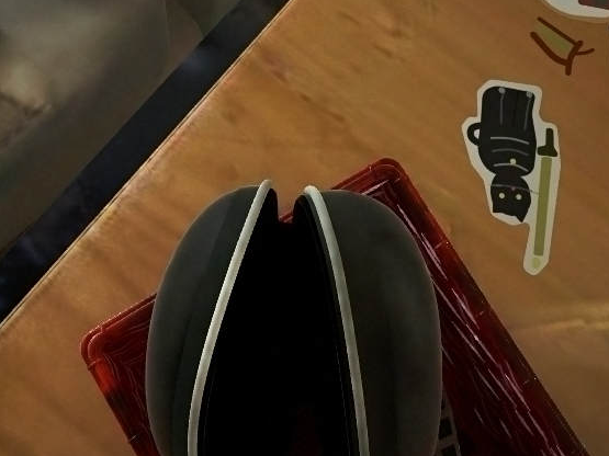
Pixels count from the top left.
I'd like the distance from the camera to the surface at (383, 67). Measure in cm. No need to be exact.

About 40 cm

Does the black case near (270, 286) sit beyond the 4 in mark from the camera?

Yes

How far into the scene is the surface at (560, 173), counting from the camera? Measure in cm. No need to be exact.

About 40 cm

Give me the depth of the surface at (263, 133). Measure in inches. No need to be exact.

About 15 in

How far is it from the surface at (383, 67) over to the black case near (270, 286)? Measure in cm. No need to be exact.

About 20 cm

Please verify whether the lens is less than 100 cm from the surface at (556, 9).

Yes

